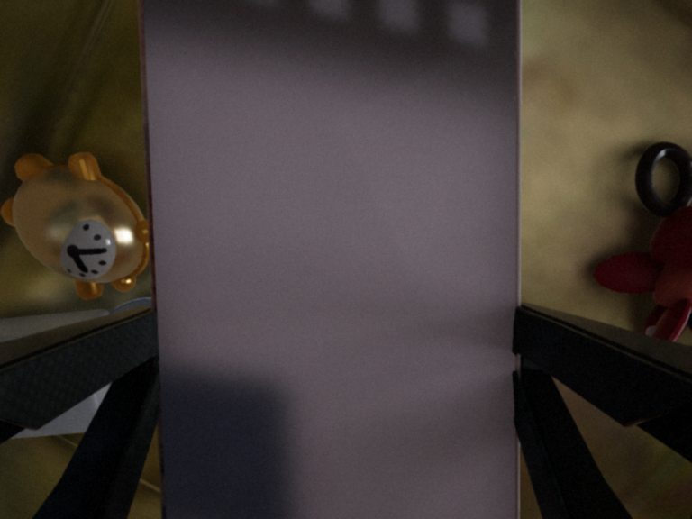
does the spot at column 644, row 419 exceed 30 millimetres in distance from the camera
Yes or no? Yes.
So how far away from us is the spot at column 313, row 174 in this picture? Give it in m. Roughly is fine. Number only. 0.10
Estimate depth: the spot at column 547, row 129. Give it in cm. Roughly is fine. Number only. 18
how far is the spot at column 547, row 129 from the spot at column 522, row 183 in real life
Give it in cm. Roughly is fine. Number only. 2
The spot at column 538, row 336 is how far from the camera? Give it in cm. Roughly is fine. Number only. 9
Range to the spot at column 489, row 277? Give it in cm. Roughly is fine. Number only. 10
